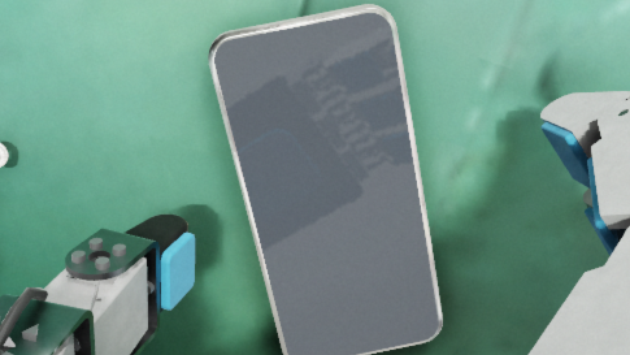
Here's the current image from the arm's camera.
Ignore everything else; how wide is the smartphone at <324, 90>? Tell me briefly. I'd estimate 0.074 m.
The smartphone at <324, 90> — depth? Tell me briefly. Its depth is about 0.246 m.
